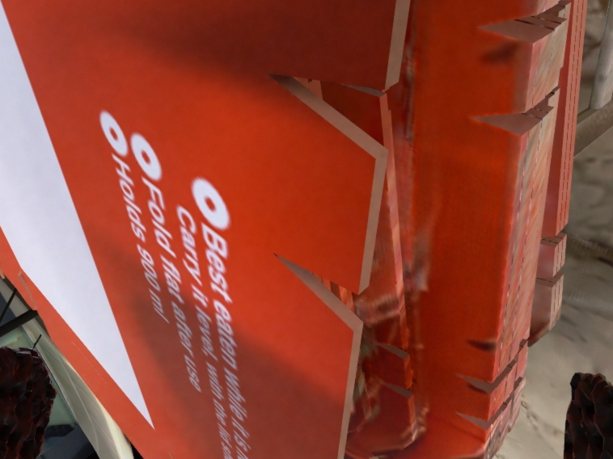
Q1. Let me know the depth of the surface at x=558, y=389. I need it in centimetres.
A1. The depth is 85.4cm.

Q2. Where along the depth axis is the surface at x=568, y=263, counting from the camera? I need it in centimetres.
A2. It's roughly 72.1cm from the lens.

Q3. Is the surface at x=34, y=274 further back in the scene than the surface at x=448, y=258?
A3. yes

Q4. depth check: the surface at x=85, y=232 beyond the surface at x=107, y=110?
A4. yes

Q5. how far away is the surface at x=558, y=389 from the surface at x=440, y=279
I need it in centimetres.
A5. They're about 81.2cm apart.

